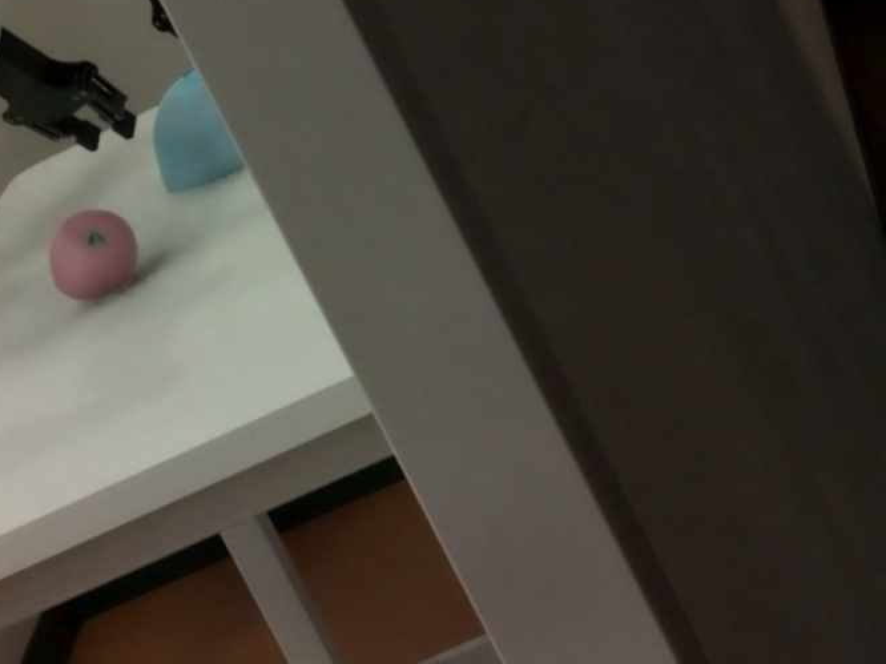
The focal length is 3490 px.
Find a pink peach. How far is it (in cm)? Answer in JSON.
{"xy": [89, 240], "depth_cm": 251.9}
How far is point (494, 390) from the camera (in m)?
1.265
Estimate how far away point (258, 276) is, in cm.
236.2
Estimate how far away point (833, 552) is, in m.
2.020
